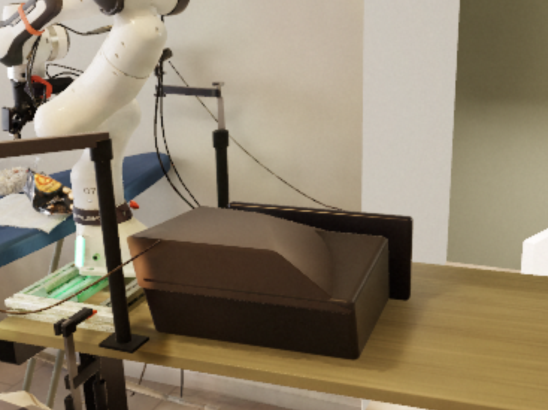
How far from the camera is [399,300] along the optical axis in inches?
61.58

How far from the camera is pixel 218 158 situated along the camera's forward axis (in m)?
1.787

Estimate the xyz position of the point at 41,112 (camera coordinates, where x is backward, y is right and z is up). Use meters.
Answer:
(-1.534, -0.477, 0.190)

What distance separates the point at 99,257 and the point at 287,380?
0.582m

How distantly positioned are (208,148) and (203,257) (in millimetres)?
1147

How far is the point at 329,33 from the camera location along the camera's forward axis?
216.8 centimetres

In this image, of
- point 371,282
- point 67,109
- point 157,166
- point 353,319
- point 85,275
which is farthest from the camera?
point 157,166

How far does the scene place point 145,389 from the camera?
253.7 centimetres

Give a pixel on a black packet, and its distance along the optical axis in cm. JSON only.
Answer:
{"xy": [36, 185], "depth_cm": 190.8}

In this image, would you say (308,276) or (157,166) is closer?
(308,276)

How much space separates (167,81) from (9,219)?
2.592 feet

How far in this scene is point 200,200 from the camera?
2.518 meters

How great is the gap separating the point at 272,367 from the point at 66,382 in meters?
0.417

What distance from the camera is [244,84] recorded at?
91.65 inches

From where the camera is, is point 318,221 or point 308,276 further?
point 318,221

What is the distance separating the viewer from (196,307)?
1368 mm

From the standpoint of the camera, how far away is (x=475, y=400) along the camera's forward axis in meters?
1.176

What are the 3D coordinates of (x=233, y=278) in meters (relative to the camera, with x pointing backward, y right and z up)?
(-1.314, -0.072, -0.132)
